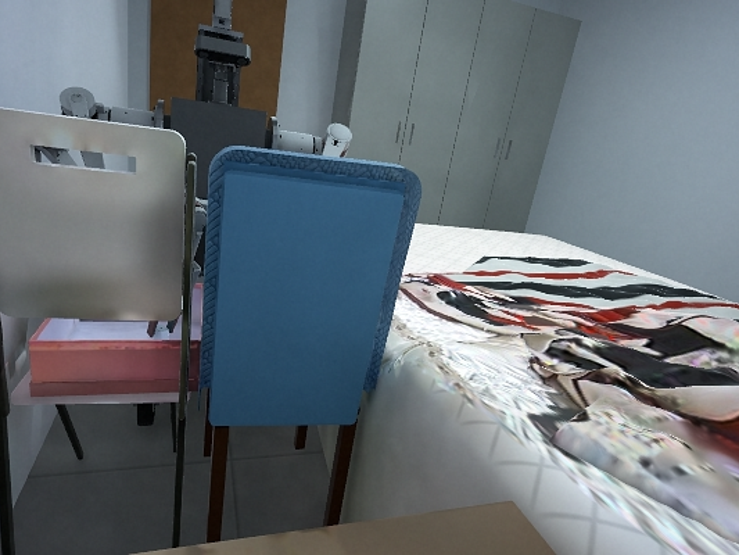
> please estimate depth for the red black white patterned blanket at pixel [657, 425]
~66.3 centimetres
> please estimate depth for the folding chair at pixel [51, 210]
~68.7 centimetres
> please estimate depth for pixel [605, 430]
~62.3 centimetres
> please estimate depth for pixel [207, 167]
~130.1 centimetres
> please estimate depth for pixel [31, 386]
~80.9 centimetres
